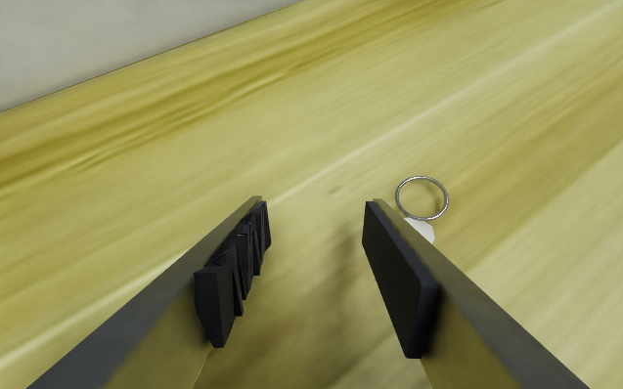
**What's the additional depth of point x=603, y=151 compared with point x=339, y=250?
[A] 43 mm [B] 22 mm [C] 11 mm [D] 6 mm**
[B] 22 mm

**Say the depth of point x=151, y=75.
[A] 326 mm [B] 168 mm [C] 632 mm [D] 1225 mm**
[B] 168 mm

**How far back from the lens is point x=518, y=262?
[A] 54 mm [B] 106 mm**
[B] 106 mm

